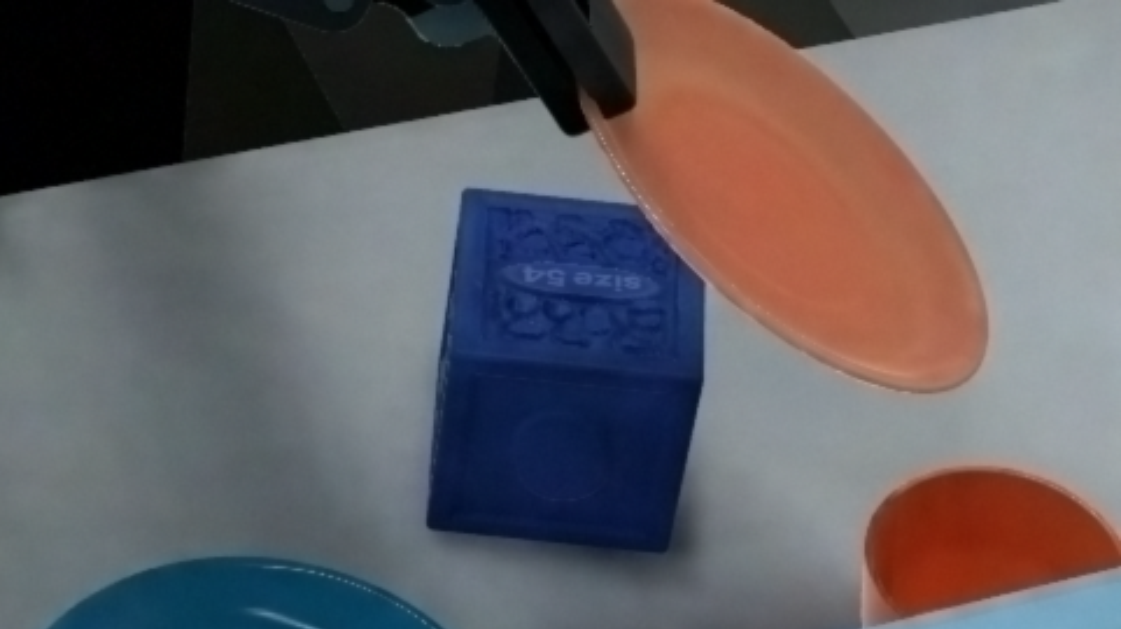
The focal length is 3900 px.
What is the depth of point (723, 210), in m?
0.713
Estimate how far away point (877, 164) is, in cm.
75.7
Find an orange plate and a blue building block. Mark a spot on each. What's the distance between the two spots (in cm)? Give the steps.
Orange plate: pixel (746, 187), depth: about 72.4 cm
Blue building block: pixel (530, 362), depth: about 80.9 cm
Gap across the image: about 4.4 cm
Depth gap = 80.9 - 72.4 = 8.5 cm
Distance = sqrt(gap across the image^2 + depth gap^2) = sqrt(4.4^2 + 8.5^2) = 9.6 cm
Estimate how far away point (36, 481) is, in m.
0.848
